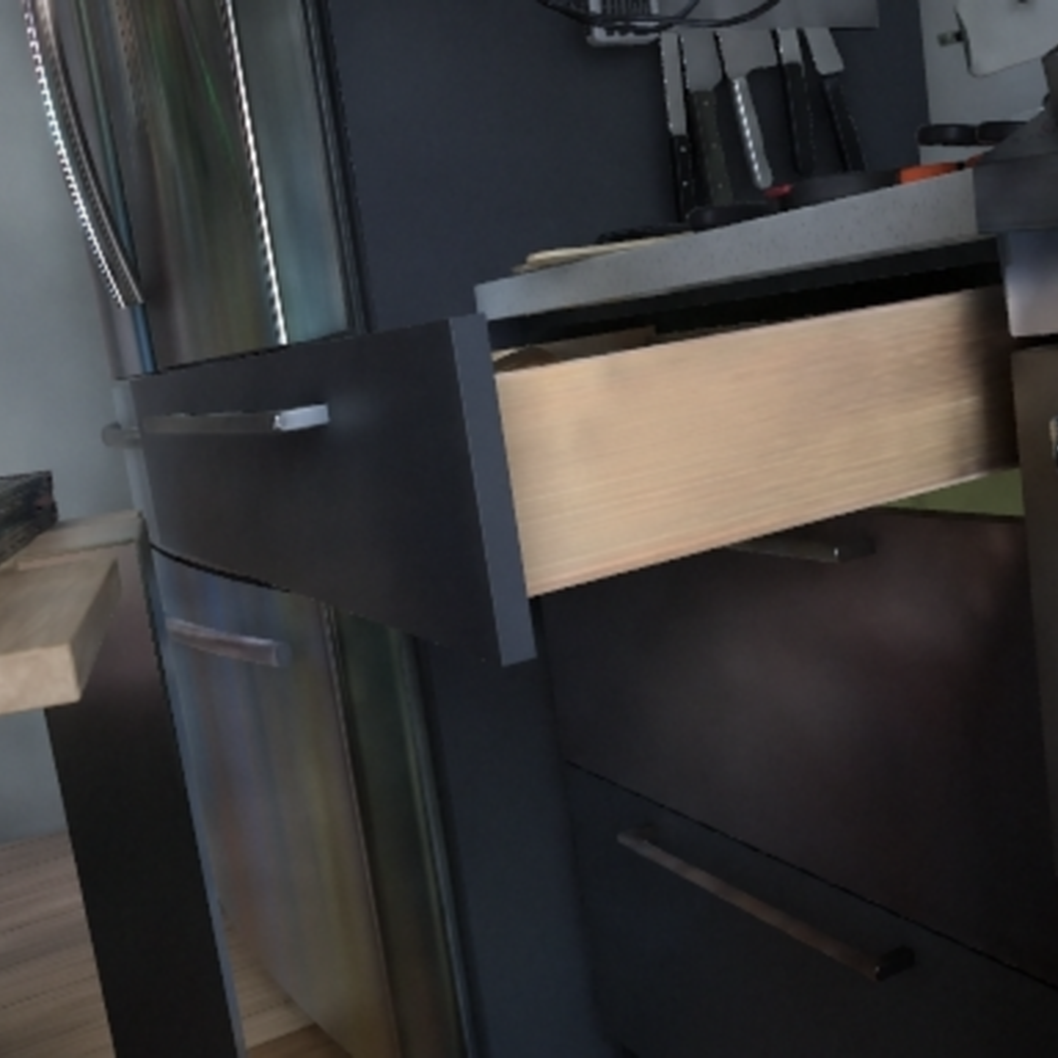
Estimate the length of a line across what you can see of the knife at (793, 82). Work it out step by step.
True size ≈ 16.2 cm
Edges: (786, 30), (806, 176)
Apparent size = √((806 − 786)² + (176 − 30)²) = 147 px
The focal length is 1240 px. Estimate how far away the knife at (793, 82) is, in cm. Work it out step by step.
Depth = focal length × true size / apparent size = 1240 × 16.2 / 147 = 136.7 cm
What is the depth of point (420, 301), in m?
1.26
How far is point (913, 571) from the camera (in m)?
0.83
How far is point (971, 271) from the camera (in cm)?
148.4
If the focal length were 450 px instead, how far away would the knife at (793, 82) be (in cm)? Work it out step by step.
Depth = focal length × true size / apparent size = 450 × 16.2 / 147 = 49.6 cm
